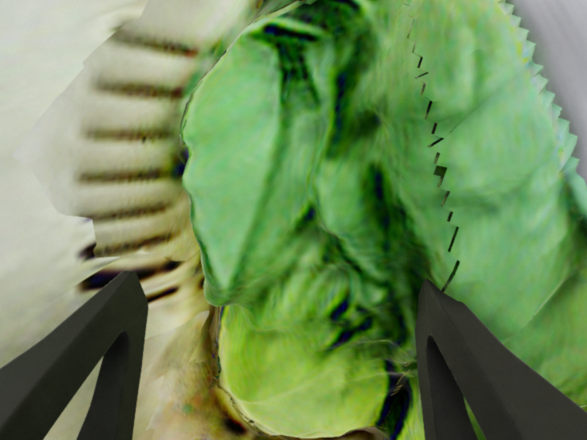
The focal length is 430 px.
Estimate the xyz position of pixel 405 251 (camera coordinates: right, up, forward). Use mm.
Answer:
(25, -7, 94)

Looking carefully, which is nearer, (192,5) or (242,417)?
(192,5)

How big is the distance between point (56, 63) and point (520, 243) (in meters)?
0.101

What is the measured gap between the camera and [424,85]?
0.082m

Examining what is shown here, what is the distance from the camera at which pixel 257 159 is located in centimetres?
10.1

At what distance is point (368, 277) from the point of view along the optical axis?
0.101m

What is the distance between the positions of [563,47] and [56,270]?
5.07 inches

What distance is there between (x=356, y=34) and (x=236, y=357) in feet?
0.319

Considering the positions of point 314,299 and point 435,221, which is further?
point 314,299

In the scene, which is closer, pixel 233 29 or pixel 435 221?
pixel 435 221

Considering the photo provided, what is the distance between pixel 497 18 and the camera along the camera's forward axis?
0.074m

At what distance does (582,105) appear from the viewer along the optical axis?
0.077 m

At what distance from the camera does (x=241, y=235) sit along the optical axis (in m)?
0.101

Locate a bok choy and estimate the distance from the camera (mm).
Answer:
[337,103], 103 mm

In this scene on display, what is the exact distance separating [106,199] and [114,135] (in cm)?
1.7

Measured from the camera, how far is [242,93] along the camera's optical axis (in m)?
0.101

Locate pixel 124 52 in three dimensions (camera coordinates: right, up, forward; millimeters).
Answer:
(-38, 37, 87)

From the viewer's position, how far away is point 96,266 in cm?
10.5
